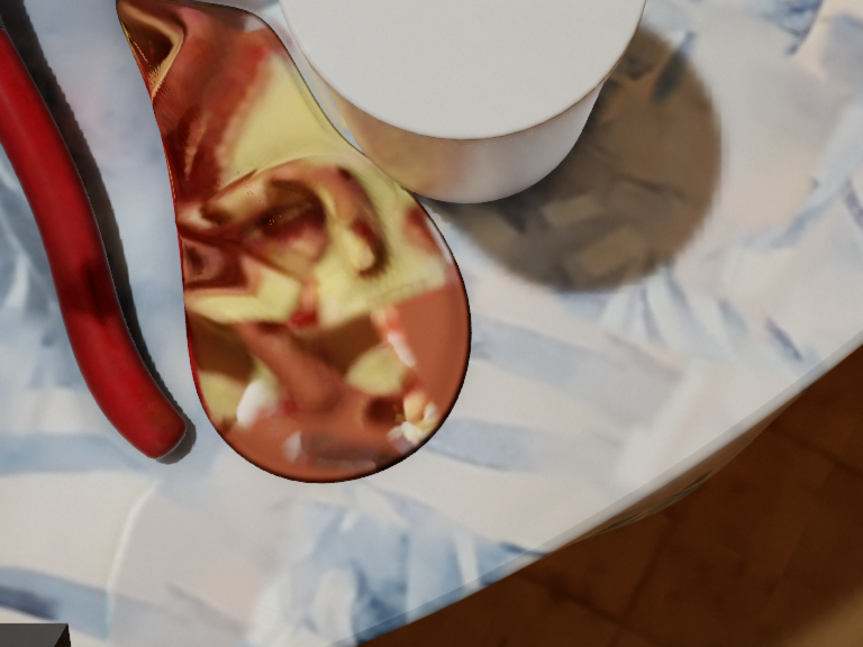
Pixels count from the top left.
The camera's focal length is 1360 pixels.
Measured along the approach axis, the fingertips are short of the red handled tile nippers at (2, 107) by 20.4cm.
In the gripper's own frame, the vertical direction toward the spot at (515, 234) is down.
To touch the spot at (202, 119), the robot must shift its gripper 8.5cm left, 0.7cm up and 22.7cm forward.
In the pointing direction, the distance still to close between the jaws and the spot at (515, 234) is 22.4cm.
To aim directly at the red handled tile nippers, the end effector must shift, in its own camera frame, up.
